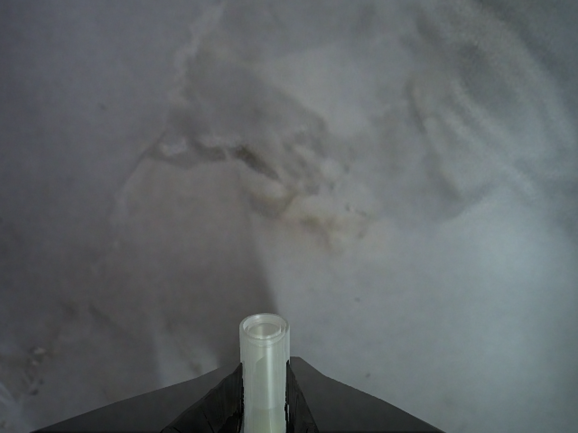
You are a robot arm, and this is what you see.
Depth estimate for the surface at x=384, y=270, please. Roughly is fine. 12 centimetres.
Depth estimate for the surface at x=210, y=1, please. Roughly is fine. 10 centimetres.
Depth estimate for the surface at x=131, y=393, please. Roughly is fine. 14 centimetres.
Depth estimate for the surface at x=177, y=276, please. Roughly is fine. 13 centimetres.
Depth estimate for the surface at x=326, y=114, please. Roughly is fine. 11 centimetres.
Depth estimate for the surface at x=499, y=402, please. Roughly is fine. 13 centimetres.
